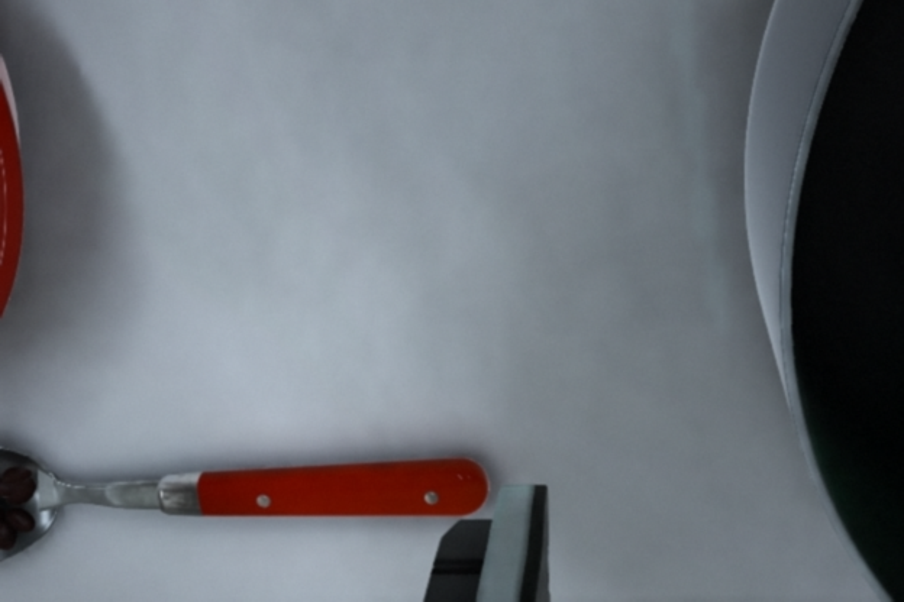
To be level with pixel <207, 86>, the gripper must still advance 148 mm.
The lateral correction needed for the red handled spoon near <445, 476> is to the left.
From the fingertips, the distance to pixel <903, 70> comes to 158 mm.
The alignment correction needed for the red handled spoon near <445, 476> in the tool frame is 71 mm to the left and 61 mm down.
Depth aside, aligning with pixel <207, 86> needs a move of 130 mm to the left and 51 mm up.
